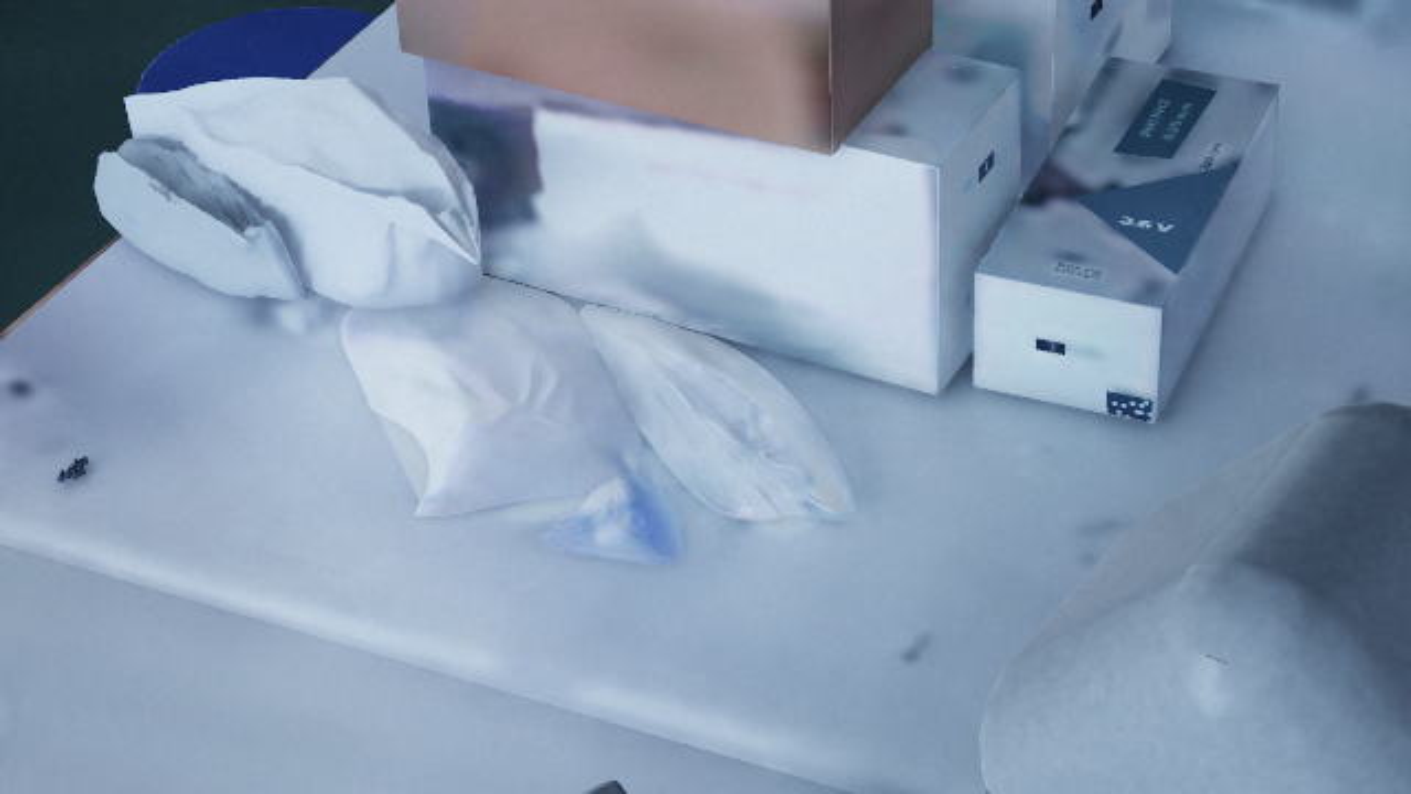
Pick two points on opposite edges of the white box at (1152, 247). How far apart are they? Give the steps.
True size ≈ 16.0 cm
Edge pixels: (1027, 185), (1225, 284)
Apparent size = √((1225 − 1027)² + (284 − 185)²) = 221 px
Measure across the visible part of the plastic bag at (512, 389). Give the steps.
True size ≈ 15.8 cm
Edge pixels: (381, 421), (608, 367)
Apparent size = √((608 − 381)² + (421 − 367)²) = 233 px
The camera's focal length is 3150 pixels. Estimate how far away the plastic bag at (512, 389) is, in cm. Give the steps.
Distance from the camera = focal length × true size ÷ apparent size = 3150 × 15.8 ÷ 233 = 213.6 cm
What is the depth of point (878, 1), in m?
2.031
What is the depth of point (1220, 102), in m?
2.226
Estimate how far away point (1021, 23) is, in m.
2.226
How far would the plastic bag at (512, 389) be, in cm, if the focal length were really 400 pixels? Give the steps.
Distance from the camera = focal length × true size ÷ apparent size = 400 × 15.8 ÷ 233 = 27.1 cm
